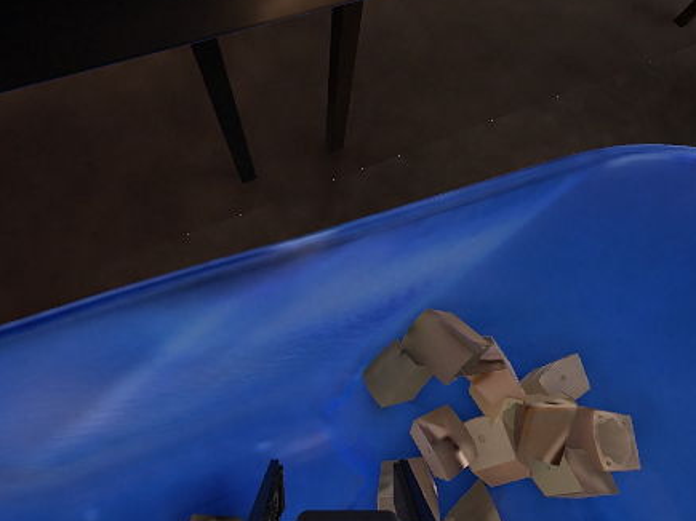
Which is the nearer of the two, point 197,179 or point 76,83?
point 197,179

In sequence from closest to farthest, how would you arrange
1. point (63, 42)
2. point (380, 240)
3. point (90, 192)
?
point (63, 42) < point (380, 240) < point (90, 192)

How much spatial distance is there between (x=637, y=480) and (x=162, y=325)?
13.64 inches

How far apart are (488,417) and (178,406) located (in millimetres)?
209

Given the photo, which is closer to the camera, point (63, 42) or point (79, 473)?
point (63, 42)

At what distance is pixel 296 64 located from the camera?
972mm

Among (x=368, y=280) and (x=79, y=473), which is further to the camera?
(x=79, y=473)

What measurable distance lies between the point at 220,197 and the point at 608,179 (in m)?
0.788

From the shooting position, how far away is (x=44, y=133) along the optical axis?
81.0 cm

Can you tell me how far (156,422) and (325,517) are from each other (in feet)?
0.603

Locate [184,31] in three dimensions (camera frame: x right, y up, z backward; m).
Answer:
(-0.041, 0.057, -0.079)

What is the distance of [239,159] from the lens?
73.4cm

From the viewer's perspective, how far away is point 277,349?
0.191 metres

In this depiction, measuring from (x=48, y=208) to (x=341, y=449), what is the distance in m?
0.914

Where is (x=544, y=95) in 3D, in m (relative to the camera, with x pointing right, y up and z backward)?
(0.592, 0.504, -1.028)

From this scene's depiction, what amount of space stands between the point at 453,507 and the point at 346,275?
0.684 feet

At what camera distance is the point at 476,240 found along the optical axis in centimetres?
17.6

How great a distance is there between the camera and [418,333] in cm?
22.6

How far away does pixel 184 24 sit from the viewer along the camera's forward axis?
0.077 m

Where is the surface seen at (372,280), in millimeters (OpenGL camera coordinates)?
(11, -10, -168)

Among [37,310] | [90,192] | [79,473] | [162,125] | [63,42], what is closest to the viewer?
[63,42]

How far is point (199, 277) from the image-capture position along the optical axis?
119mm

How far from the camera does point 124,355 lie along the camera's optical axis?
0.138 metres
